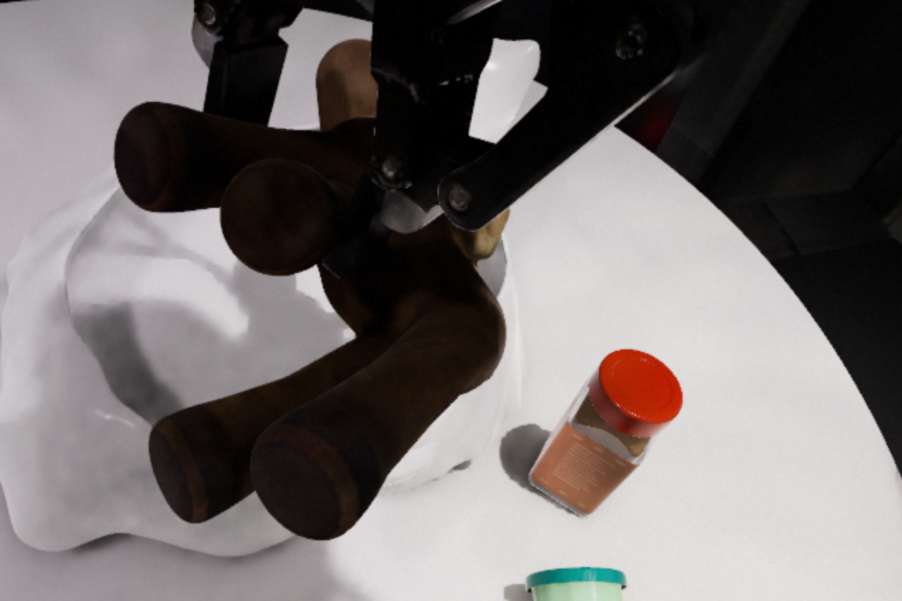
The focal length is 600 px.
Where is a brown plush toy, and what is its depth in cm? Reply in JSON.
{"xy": [370, 383], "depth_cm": 14.7}
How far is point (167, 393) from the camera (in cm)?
35.6
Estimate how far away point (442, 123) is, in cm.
15.2
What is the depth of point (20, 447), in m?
0.295
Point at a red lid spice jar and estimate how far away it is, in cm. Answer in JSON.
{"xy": [605, 456], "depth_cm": 31.5}
